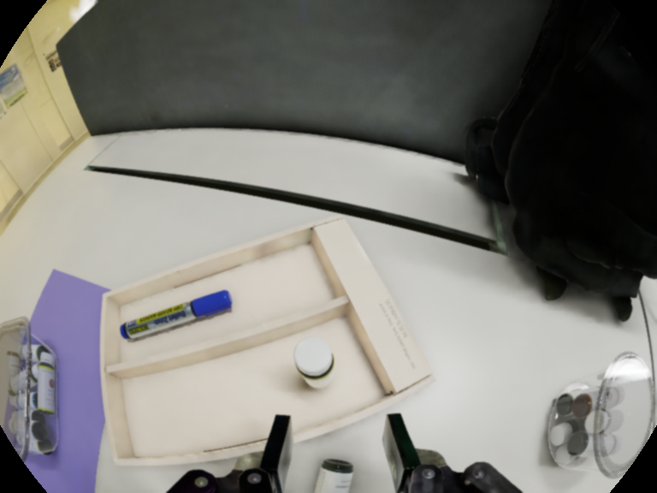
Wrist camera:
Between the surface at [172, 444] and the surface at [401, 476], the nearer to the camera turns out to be the surface at [401, 476].
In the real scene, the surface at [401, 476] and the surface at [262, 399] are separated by 0.144 m, point to point.
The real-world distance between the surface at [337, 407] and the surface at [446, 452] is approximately 0.104 m.
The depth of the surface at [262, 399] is 0.182 m.
